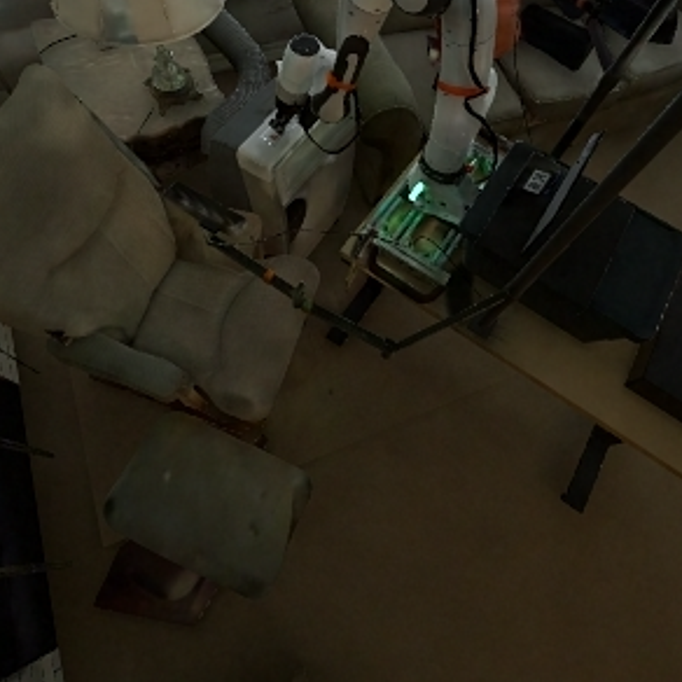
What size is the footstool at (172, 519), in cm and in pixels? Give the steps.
Real size ~ 50.4 cm
Endpoints: (105, 499), (284, 552)
Size in the image = sqrt((284 - 105)**2 + (552 - 499)**2) = 187 px
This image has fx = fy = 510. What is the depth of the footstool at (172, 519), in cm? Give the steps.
Depth = focal length * real size / size in the image = 510 * 50.4 / 187 = 137.5 cm
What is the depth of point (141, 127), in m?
1.784
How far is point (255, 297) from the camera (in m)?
1.677
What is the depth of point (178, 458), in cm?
141.6
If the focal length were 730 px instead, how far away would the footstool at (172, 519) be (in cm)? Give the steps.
Depth = focal length * real size / size in the image = 730 * 50.4 / 187 = 196.7 cm
